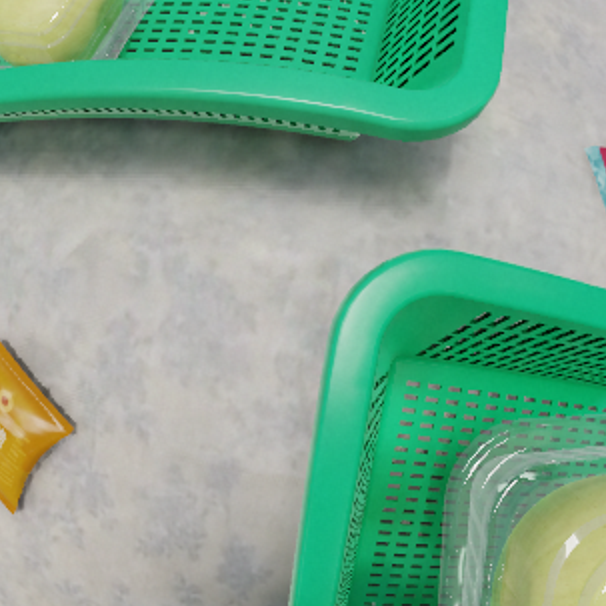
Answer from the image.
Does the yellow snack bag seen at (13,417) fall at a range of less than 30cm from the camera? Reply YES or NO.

YES

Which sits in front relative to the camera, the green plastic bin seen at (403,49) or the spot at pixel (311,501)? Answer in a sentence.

Between the green plastic bin seen at (403,49) and the spot at pixel (311,501), the lens is nearest to the spot at pixel (311,501).

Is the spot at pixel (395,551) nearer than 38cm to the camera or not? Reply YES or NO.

YES

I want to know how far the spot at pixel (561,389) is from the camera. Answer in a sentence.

The depth at the spot at pixel (561,389) is 23.0cm.

